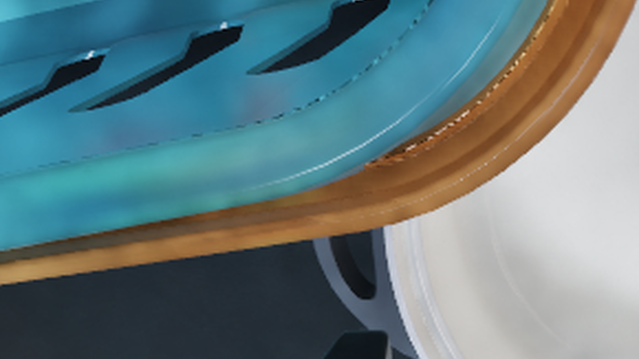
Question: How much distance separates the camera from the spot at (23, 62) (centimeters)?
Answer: 27.7 cm.

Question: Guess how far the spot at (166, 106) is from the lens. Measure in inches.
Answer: Somewhere near 6.9 in.

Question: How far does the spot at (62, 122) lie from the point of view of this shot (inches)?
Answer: Roughly 7.3 in.

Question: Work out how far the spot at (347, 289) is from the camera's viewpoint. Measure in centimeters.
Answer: The spot at (347, 289) sits about 22.0 cm away.

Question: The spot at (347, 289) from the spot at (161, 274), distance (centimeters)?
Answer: About 7.7 cm apart.

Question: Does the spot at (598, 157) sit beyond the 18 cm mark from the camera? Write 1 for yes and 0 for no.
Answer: 1

